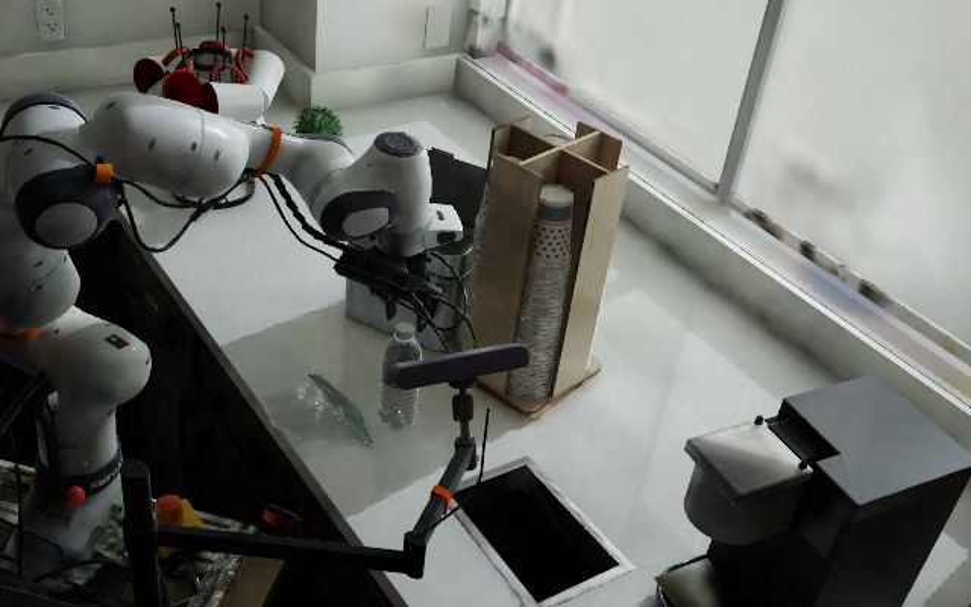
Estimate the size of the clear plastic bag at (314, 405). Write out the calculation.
Actual size ≈ 16.3 cm
Opposite edges: (262, 402), (358, 409)
Size in pixels = √((358 - 262)² + (409 - 402)²) = 96 px
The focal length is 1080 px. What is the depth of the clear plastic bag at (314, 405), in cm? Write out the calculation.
Distance = focal length · actual size / size in pixels = 1080 · 16.3 / 96 = 183.4 cm
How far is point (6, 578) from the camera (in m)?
1.56
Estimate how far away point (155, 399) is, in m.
2.48
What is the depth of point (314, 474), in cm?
174.0
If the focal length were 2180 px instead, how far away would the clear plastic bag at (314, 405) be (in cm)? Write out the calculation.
Distance = focal length · actual size / size in pixels = 2180 · 16.3 / 96 = 370.1 cm
